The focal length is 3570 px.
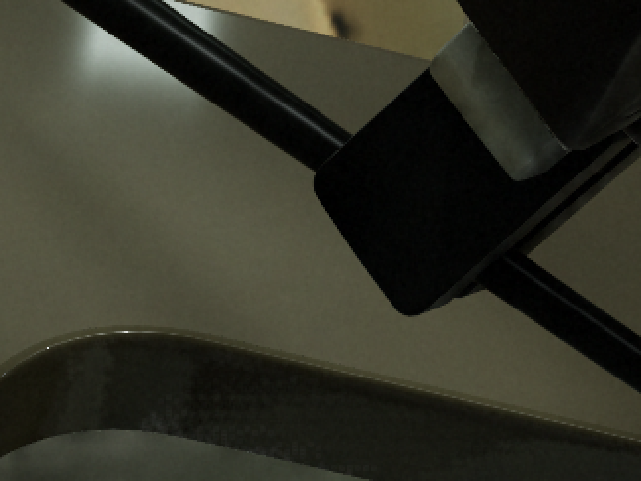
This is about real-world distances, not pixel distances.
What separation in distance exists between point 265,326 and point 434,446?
0.033 metres

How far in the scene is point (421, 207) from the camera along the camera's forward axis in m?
0.410

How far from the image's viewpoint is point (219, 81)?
430mm

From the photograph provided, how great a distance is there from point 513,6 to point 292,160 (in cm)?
22.8

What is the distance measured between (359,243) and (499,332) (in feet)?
0.505

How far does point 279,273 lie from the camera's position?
22.23 inches

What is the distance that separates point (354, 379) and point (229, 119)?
6.5 cm

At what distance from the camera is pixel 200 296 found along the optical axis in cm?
55.5

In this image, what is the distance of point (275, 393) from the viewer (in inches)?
21.70

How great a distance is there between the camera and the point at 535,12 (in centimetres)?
36.0

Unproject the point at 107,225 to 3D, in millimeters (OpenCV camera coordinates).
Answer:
(-34, -2, 563)

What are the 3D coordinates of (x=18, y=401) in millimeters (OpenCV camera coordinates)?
(-45, 24, 537)

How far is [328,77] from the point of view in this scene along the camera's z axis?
61.2 centimetres

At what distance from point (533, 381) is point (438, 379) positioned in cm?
1.6

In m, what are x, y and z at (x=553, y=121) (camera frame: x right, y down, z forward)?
(0.024, -0.012, 0.369)

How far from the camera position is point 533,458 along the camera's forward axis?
55.6 centimetres

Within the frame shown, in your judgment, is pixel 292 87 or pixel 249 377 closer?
pixel 249 377

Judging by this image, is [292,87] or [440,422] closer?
[440,422]

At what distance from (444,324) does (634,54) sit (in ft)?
0.717

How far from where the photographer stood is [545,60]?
36.3 centimetres
